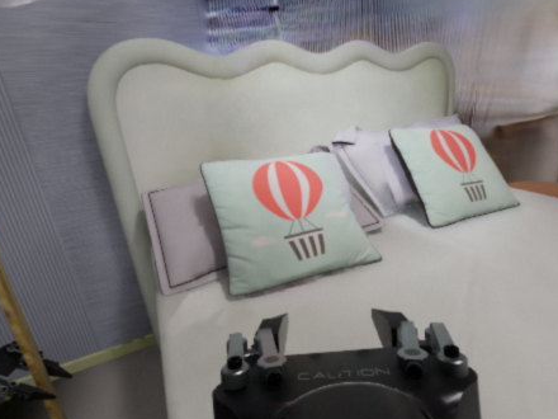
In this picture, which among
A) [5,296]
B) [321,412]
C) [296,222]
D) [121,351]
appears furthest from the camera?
[121,351]

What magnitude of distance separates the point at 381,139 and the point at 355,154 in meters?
0.13

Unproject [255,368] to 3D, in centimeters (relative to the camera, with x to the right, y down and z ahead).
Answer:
(-0.9, 6.3, 12.7)

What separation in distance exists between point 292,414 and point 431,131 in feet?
4.27

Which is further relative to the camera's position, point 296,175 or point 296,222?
point 296,175

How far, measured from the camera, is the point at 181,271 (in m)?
0.88

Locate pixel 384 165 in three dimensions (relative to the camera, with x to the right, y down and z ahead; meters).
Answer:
(0.428, -0.181, 1.232)

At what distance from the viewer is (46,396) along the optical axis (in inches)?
22.64

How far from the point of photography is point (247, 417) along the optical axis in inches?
3.92

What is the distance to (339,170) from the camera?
1.01 metres

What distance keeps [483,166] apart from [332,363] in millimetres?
1289

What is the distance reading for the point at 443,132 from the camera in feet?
3.90

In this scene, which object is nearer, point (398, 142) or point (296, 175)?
point (296, 175)

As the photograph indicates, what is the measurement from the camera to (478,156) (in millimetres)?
1156

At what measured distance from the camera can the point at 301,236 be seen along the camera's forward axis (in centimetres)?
82.9

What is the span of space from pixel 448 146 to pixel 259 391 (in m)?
1.26

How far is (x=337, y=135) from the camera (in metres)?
1.27

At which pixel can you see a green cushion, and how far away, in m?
(439, 159), 1.106 m
